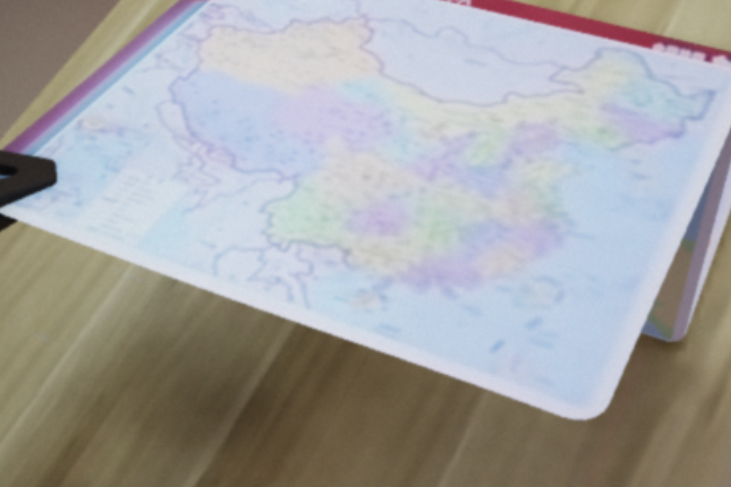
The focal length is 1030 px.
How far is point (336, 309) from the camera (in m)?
0.378
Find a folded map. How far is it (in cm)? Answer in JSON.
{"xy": [571, 217], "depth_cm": 40.7}
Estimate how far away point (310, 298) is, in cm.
38.2
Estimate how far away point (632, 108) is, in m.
0.455
